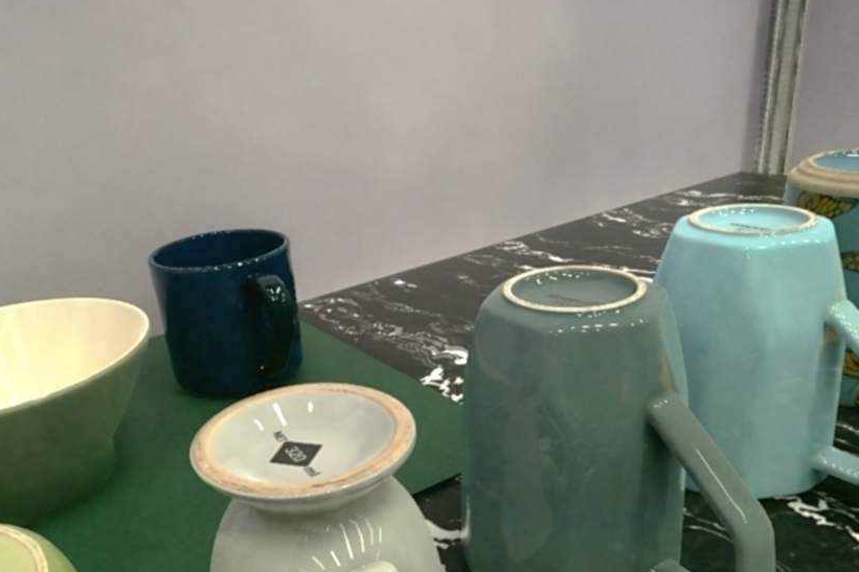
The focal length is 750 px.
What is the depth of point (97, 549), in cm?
33.7
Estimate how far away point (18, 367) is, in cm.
43.6
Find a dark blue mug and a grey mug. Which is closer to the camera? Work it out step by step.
Dark blue mug: pixel (250, 311), depth ≈ 44.1 cm
Grey mug: pixel (547, 526), depth ≈ 25.7 cm
Depths: 25.7 < 44.1
Closer: grey mug
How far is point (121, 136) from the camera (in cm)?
54.6
